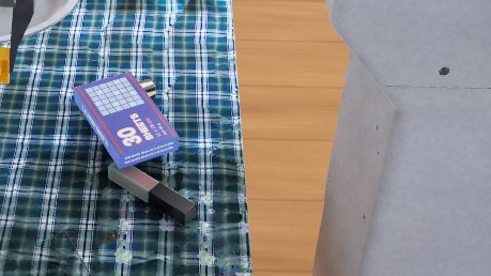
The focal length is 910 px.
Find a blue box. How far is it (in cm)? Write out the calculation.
Pixel: (107, 108)
Edge pixels: (98, 136), (152, 101)
Size in pixels = √((152 - 98)² + (136 - 101)²) = 64 px
Physical size ≈ 7.0 cm
Depth = focal length × physical size / size in pixels = 910 × 7.0 / 64 = 99.5 cm
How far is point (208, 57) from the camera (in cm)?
107.4
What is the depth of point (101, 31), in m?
1.11
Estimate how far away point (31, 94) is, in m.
1.02
